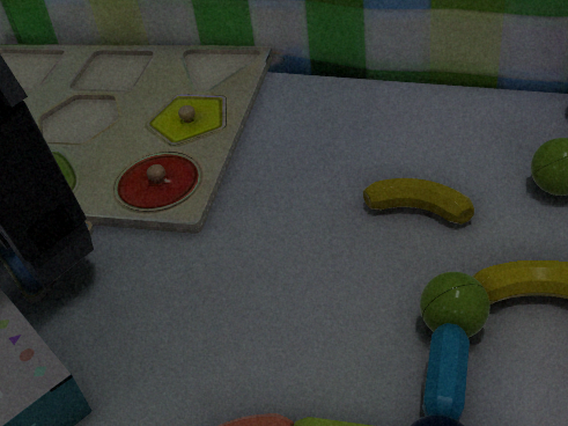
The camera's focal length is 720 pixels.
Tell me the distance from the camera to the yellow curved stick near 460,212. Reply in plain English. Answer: In camera coordinates, the yellow curved stick near 460,212 has a depth of 0.437 metres.
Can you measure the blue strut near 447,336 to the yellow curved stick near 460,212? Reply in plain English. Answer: The distance separating the blue strut near 447,336 and the yellow curved stick near 460,212 is roughly 0.106 metres.
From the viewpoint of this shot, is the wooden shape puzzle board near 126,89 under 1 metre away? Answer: Yes.
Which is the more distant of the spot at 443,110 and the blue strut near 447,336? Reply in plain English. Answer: Ranking the spot at 443,110 and the blue strut near 447,336 by depth, the farther comes out as the spot at 443,110.
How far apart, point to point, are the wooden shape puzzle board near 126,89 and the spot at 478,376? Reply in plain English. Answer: The distance from the wooden shape puzzle board near 126,89 to the spot at 478,376 is 0.383 metres.
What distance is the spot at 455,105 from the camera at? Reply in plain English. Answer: The camera is separated from the spot at 455,105 by 0.537 metres.
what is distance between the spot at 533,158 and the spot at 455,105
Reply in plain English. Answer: The segment joining the spot at 533,158 and the spot at 455,105 has a length of 0.104 metres.
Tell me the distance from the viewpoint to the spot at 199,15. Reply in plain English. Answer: In this image, the depth of the spot at 199,15 is roughly 0.616 metres.
